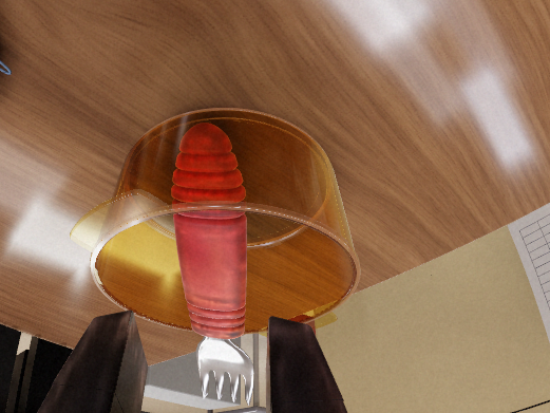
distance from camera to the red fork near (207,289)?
Approx. 138 mm.
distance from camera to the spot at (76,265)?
Approx. 195 mm.
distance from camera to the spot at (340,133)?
Approx. 133 mm.
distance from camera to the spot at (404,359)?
Approx. 587 mm.
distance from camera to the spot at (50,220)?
Approx. 163 mm.
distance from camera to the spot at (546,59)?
Approx. 107 mm.
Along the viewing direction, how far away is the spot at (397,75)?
Approx. 115 mm.
